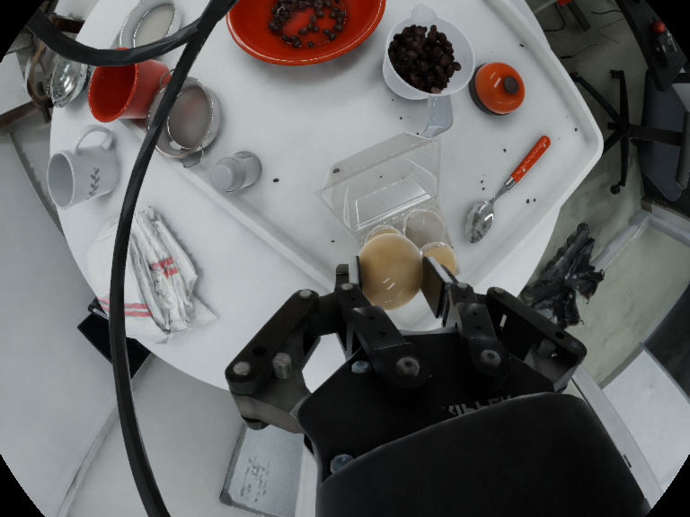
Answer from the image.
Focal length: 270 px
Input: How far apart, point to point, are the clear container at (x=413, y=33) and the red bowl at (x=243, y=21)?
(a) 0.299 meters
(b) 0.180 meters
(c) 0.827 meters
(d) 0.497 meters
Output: b
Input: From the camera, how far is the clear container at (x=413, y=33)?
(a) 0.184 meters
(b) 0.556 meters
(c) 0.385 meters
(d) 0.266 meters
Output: a
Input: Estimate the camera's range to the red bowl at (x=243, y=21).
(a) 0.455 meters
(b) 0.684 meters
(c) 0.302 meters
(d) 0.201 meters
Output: d
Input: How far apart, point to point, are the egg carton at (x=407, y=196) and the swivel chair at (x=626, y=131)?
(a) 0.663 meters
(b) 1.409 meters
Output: b
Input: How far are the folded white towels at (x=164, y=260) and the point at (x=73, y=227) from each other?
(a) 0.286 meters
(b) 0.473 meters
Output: a
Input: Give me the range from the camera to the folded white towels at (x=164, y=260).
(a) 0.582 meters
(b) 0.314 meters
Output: b
